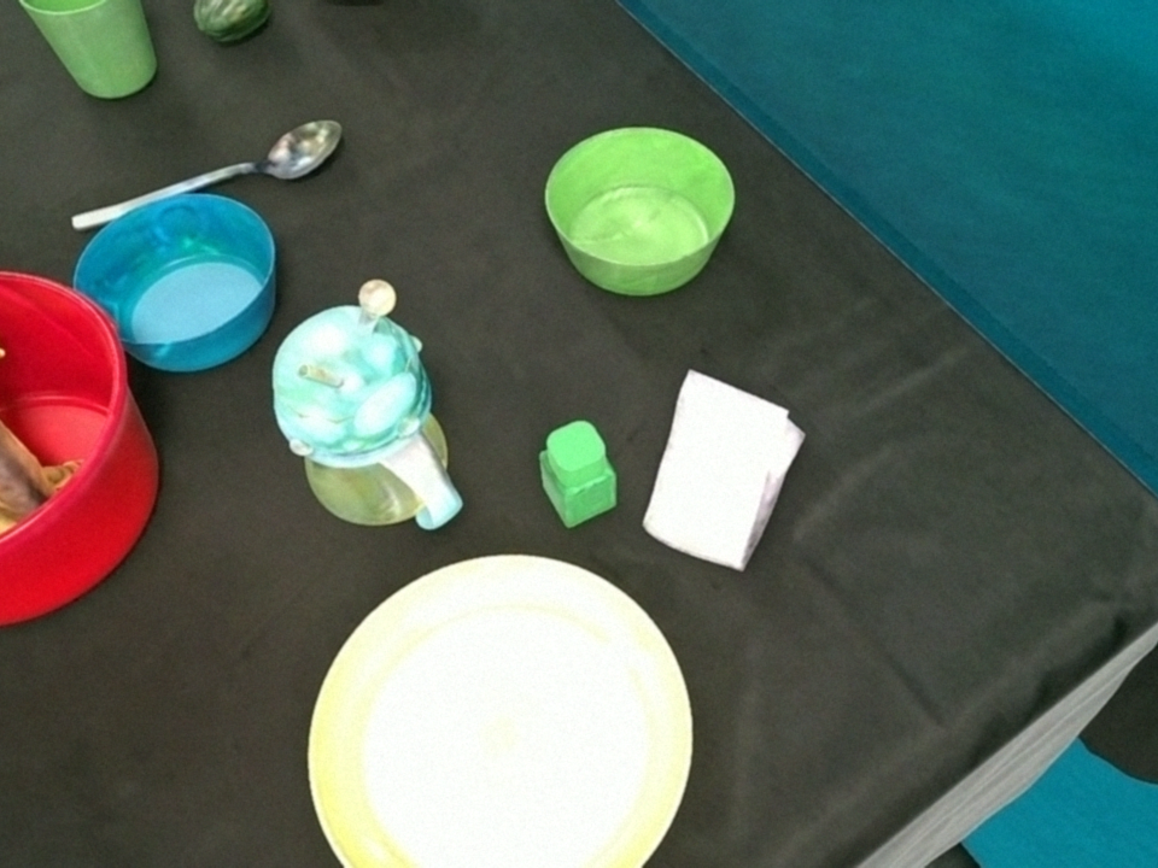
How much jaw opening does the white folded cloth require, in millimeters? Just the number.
68
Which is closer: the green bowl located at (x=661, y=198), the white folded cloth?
white folded cloth
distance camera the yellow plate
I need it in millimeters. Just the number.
546
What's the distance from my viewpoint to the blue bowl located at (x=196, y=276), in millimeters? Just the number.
712
